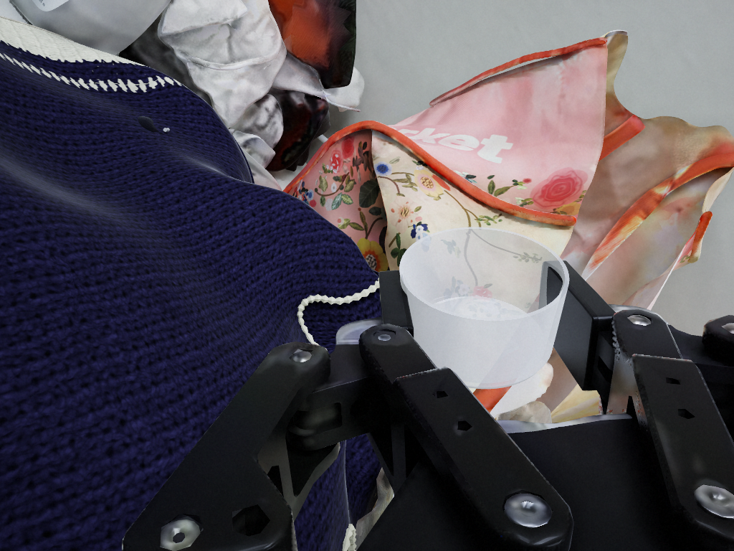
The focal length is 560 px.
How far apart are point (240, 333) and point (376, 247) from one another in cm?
20.9

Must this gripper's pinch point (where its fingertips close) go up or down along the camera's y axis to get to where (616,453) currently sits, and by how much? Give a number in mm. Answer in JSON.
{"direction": "down", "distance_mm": 24}

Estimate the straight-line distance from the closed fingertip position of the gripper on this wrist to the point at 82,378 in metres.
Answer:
0.180

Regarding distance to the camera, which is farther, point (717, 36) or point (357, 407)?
point (717, 36)

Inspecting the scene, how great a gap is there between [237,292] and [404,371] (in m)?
0.315

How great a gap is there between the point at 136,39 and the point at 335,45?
0.222m

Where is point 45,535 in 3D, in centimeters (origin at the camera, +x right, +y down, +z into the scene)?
(-12.9, 10.5, 22.5)

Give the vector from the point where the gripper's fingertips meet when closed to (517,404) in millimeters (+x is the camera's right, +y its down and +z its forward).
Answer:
(101, 109, 319)

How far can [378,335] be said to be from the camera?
126mm

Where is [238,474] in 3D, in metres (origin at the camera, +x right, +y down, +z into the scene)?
(-0.020, 0.032, 0.089)

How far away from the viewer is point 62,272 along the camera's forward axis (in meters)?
0.280

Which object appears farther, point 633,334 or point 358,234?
point 358,234

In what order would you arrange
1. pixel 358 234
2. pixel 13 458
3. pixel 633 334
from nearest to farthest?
pixel 633 334
pixel 13 458
pixel 358 234

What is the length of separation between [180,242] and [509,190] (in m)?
0.295

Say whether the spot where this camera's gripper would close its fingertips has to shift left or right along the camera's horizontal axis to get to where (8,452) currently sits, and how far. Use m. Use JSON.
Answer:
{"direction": "left", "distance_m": 0.171}

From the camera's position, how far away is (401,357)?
11.6cm

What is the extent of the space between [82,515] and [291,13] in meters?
0.581

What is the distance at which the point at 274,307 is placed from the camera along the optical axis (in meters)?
0.435

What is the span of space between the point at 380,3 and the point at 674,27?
38.6 cm

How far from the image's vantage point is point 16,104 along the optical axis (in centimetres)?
40.9

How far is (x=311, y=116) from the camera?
28.34 inches

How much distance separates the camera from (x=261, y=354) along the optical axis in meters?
0.372

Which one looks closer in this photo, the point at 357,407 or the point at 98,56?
the point at 357,407

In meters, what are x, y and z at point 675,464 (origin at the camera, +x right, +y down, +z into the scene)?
(0.044, 0.027, 0.080)

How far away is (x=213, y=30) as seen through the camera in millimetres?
590

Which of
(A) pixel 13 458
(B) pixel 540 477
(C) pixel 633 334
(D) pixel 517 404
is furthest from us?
(D) pixel 517 404

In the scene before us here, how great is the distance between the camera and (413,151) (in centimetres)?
51.8
